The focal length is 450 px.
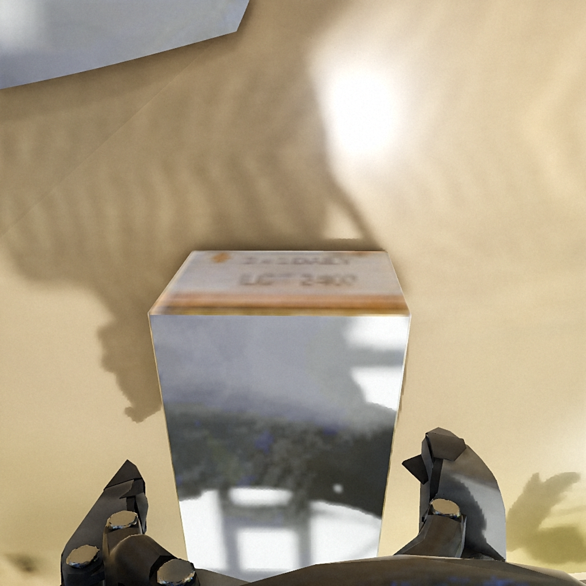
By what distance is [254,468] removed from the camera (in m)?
0.157

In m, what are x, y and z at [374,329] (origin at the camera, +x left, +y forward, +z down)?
(-0.023, 0.131, 0.010)

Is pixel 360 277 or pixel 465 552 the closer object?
pixel 465 552

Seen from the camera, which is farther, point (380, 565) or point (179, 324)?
point (179, 324)

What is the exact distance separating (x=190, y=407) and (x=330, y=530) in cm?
7.5

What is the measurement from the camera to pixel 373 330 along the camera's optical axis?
0.131 m

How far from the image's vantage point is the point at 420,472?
0.467 feet

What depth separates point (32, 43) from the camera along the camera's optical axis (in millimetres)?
124

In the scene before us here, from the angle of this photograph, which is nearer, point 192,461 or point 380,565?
point 380,565

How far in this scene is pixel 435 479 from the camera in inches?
5.14

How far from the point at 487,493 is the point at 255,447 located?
0.071 meters

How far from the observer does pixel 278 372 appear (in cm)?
13.8

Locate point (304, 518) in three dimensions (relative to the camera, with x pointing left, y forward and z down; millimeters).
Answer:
(-4, 168, 83)

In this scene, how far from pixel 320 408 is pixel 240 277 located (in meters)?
0.050

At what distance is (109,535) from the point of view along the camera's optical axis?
11.6 centimetres

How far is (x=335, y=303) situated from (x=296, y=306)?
0.039 ft

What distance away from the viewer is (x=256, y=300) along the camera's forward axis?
0.448ft
